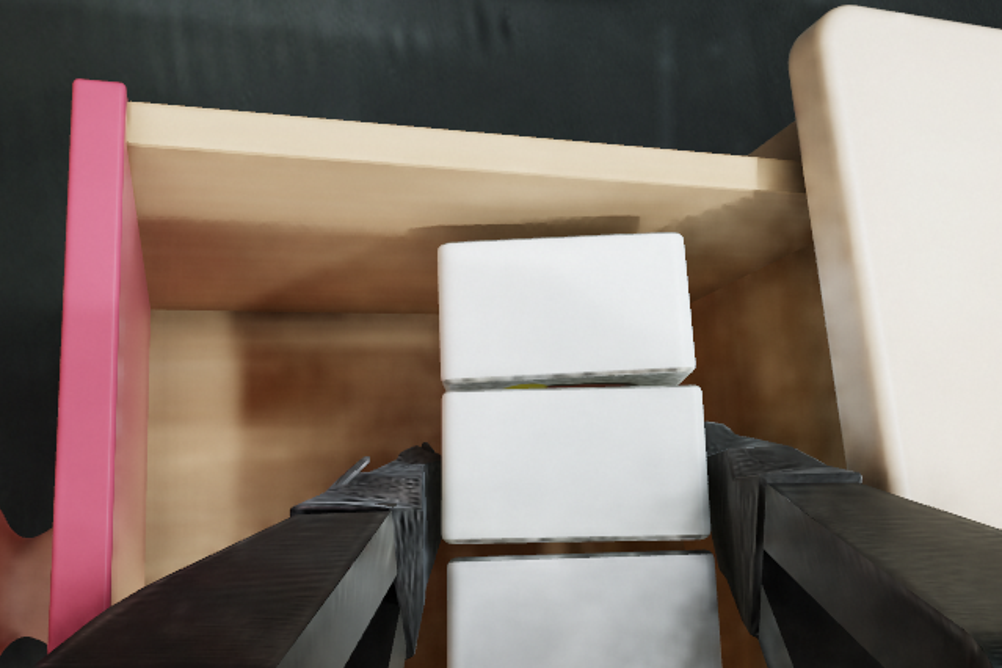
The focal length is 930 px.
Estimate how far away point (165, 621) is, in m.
0.080
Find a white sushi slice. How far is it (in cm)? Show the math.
Pixel: (522, 455)
Endpoints: (442, 467), (707, 462)
Size in pixels = √((707 - 442)² + (467 - 462)²) = 265 px
True size ≈ 3.7 cm
Distance = focal length · true size / size in pixels = 930 · 3.7 / 265 = 13.0 cm
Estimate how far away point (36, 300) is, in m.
0.188
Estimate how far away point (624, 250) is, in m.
0.137
